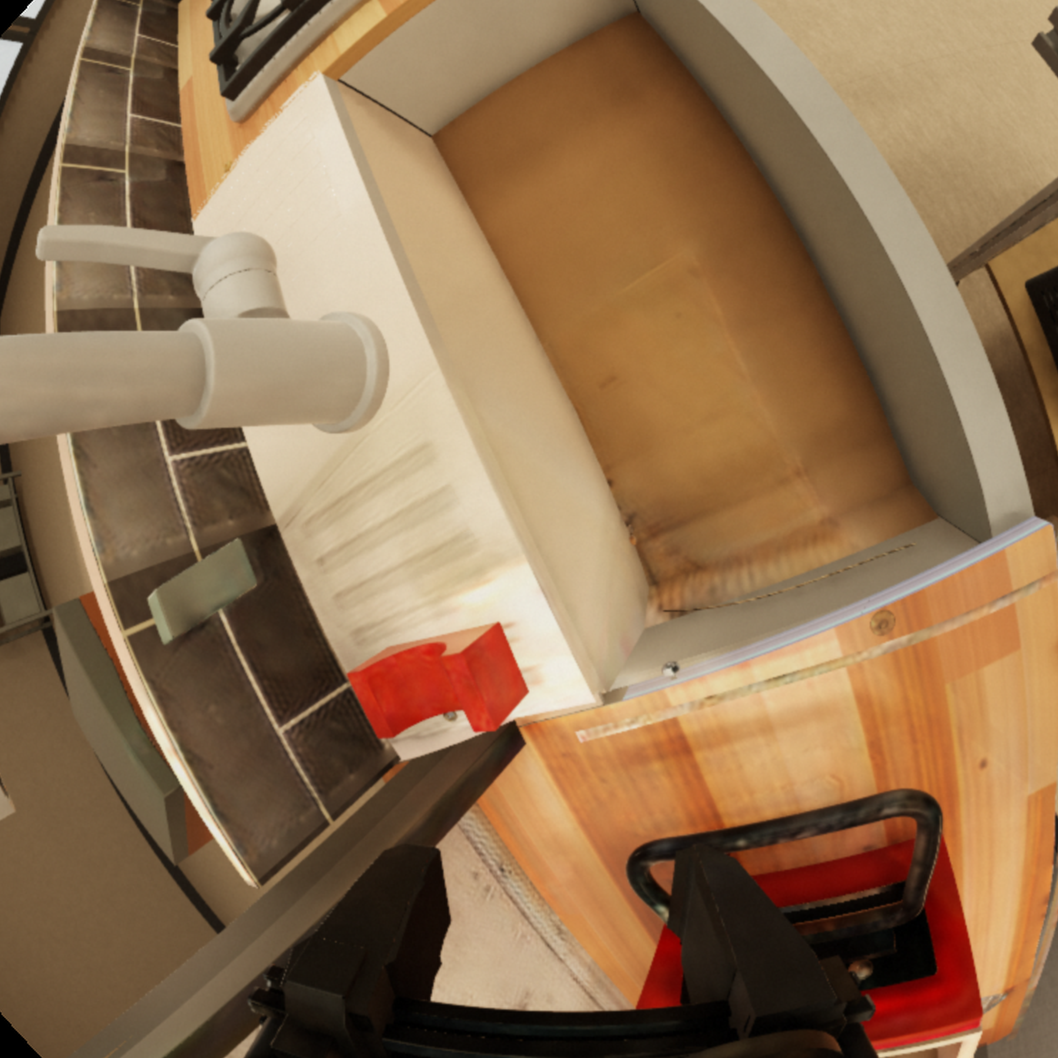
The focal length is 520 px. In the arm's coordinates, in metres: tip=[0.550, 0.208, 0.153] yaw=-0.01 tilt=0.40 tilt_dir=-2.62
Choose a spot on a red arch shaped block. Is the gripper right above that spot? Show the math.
Red arch shaped block: pixel (498, 687)
Where the gripper would land: (651, 697)
Error right in the picture ≈ -0.050 m
Error up in the picture ≈ 0.003 m
Picture right, in the arm's axes = (cos(yaw), sin(yaw)) = (cos(-0.01), sin(-0.01)) = (1.000, -0.010)
Picture up, in the arm's axes = (-sin(yaw), cos(yaw)) = (0.010, 1.000)
Move = error right × picture right + error up × picture up = -0.050 × (1.000, -0.010) + 0.003 × (0.010, 1.000) = (-0.050, 0.004) m
Target = tip + move = (0.550, 0.208) + (-0.050, 0.004) = (0.500, 0.212) m
Distance to move = √((-0.050)² + 0.004²) = 0.050 m
Lined up (within 0.02 m)? 0.050 ≥ 0.02, so no
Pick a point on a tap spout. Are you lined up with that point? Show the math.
Tap spout: pixel (137, 385)
Where the gripper would land: (651, 697)
Error right in the picture ≈ -0.114 m
Error up in the picture ≈ 0.111 m
Picture right, in the arm's axes = (cos(yaw), sin(yaw)) = (cos(-0.01), sin(-0.01)) = (1.000, -0.010)
Picture up, in the arm's axes = (-sin(yaw), cos(yaw)) = (0.010, 1.000)
Move = error right × picture right + error up × picture up = -0.114 × (1.000, -0.010) + 0.111 × (0.010, 1.000) = (-0.113, 0.112) m
Target = tip + move = (0.550, 0.208) + (-0.113, 0.112) = (0.437, 0.320) m
Distance to move = √((-0.113)² + 0.112²) = 0.159 m
Lined up (within 0.02 m)? 0.159 ≥ 0.02, so no
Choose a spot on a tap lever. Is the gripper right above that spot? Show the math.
Tap lever: pixel (116, 248)
Where the gripper would land: (651, 697)
Error right in the picture ≈ -0.157 m
Error up in the picture ≈ 0.162 m
Picture right, in the arm's axes = (cos(yaw), sin(yaw)) = (cos(-0.01), sin(-0.01)) = (1.000, -0.010)
Picture up, in the arm's axes = (-sin(yaw), cos(yaw)) = (0.010, 1.000)
Move = error right × picture right + error up × picture up = -0.157 × (1.000, -0.010) + 0.162 × (0.010, 1.000) = (-0.155, 0.164) m
Target = tip + move = (0.550, 0.208) + (-0.155, 0.164) = (0.395, 0.372) m
Distance to move = √((-0.155)² + 0.164²) = 0.226 m
Lined up (within 0.02 m)? 0.226 ≥ 0.02, so no
